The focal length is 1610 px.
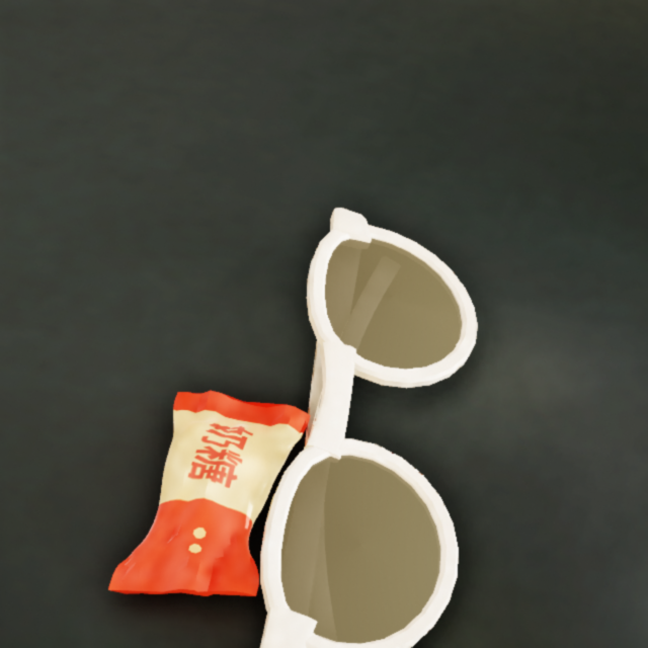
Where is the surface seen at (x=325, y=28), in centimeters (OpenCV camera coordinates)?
(0.0, -8.1, 44.3)

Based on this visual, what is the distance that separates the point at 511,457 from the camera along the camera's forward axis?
1.156 ft

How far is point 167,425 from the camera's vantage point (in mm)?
360

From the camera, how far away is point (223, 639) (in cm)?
32.3

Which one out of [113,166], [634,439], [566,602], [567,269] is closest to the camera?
[566,602]

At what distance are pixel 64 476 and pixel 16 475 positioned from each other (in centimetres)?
1.0

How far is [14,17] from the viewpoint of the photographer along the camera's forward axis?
449 mm

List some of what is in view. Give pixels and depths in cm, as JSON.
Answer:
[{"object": "white sunglasses", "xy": [390, 582], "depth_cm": 32.3}]

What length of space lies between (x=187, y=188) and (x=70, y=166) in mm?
32

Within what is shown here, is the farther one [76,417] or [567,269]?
[567,269]

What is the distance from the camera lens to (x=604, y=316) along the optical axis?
14.83 inches

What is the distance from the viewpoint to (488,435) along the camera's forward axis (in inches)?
14.02

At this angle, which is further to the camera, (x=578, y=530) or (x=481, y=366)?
(x=481, y=366)

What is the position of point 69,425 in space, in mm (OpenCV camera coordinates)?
(-57, 23, 360)

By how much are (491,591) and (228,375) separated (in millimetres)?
80

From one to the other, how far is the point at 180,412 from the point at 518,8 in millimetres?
167

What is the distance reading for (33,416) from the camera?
0.362 meters

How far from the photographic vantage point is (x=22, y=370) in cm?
37.0
